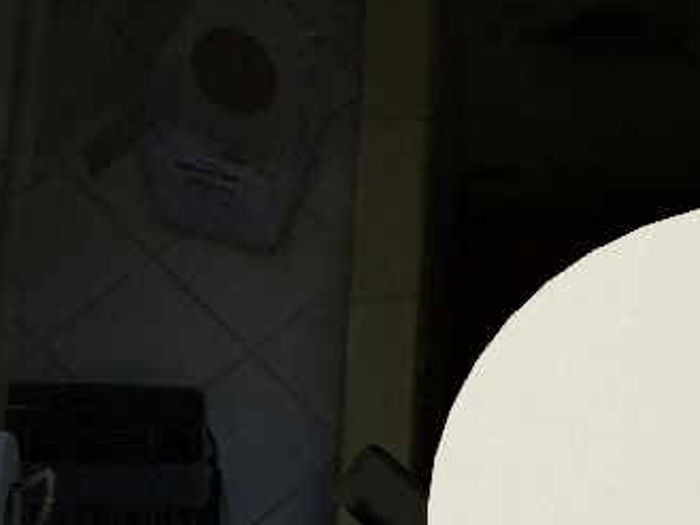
Which one is deeper in the image, the spot at pixel (213,436) or the spot at pixel (477,156)? Answer in a sentence.
Answer:
Of the spot at pixel (477,156) and the spot at pixel (213,436), the one sitting further away is the spot at pixel (477,156).
Which one is deeper in the image, the spot at pixel (154,234) or the spot at pixel (694,115)? Answer in a sentence.
Answer:
Of the spot at pixel (694,115) and the spot at pixel (154,234), the one sitting further away is the spot at pixel (694,115).
What is the direct line distance between the spot at pixel (477,156) and the spot at pixel (158,69)? I need it in metres. Answer in a sentence.
Answer:
In the real scene, the spot at pixel (477,156) and the spot at pixel (158,69) are separated by 1.1 m, point to point.
How far apart are the spot at pixel (213,436) and the spot at pixel (92,1) in real space, point to point? I need it in metres. Answer in a sentence.
Answer:
Between the spot at pixel (213,436) and the spot at pixel (92,1), the distance is 0.4 m.
Camera-to-spot at pixel (158,69) range? I need it in metres. Answer in a sentence.
Answer:
The range from the camera to the spot at pixel (158,69) is 3.8 m.
What distance is there between the spot at pixel (694,115) and the spot at pixel (154,234)? I need it in metres. Answer in a sentence.
Answer:
Going straight from the spot at pixel (694,115) to the spot at pixel (154,234) covers 0.9 m.
